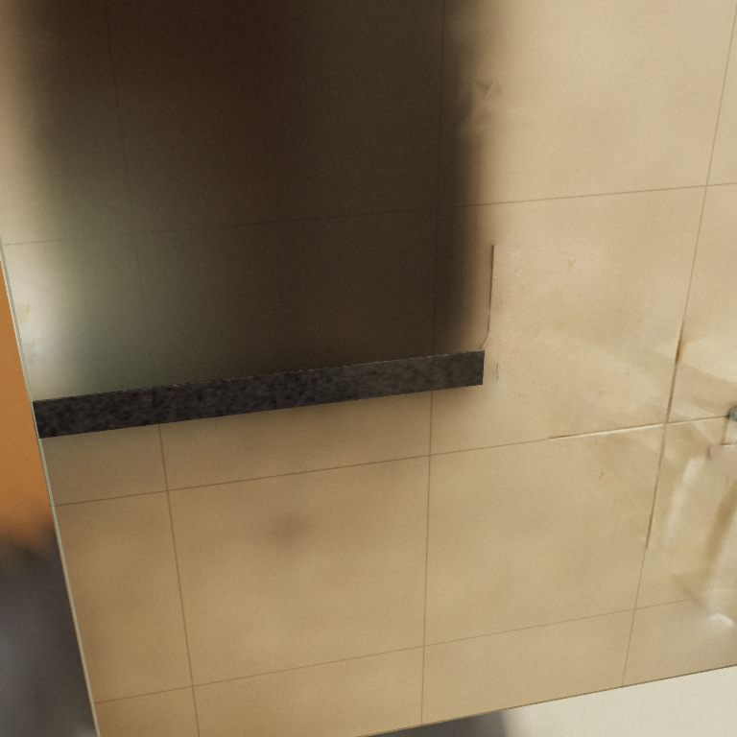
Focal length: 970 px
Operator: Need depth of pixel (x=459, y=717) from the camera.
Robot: Around 2.21m
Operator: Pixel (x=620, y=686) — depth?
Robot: Around 2.29m
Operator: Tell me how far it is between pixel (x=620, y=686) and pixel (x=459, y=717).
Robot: Around 0.40m
